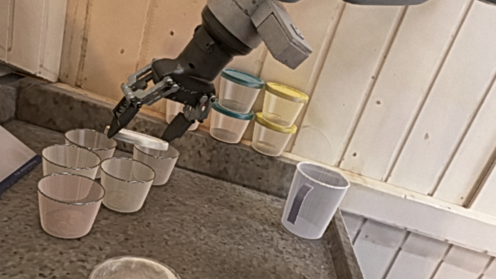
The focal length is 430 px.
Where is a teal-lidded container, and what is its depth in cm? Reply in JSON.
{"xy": [230, 94], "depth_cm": 74.1}
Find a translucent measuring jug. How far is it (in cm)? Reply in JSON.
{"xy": [316, 209], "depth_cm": 67.8}
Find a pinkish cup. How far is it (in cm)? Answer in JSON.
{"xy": [79, 201], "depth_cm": 56.0}
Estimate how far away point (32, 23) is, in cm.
65.2
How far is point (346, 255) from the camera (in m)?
0.669
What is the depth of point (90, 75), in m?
0.801
